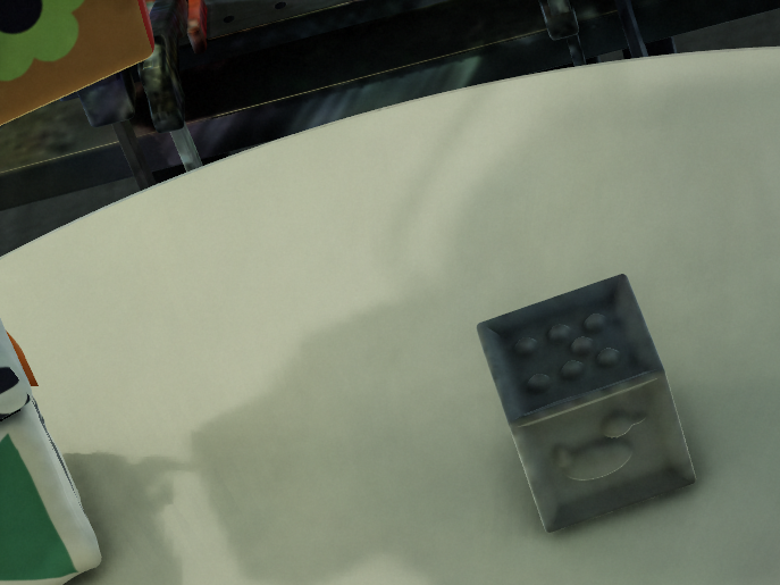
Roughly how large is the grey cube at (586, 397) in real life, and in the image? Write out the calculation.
Real span ≈ 7.6 cm
Edges: (552, 297), (624, 507)
Span in the image = sqrt((624 - 552)^2 + (507 - 297)^2) = 222 px
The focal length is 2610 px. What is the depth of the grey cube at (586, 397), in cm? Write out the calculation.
Distance = focal length * real span / span in the image = 2610 * 7.6 / 222 = 89.4 cm
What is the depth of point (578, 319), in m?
0.887
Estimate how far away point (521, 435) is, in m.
0.857
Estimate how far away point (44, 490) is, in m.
0.902
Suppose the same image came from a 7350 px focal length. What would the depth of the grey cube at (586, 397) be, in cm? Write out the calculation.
Distance = focal length * real span / span in the image = 7350 * 7.6 / 222 = 251.6 cm
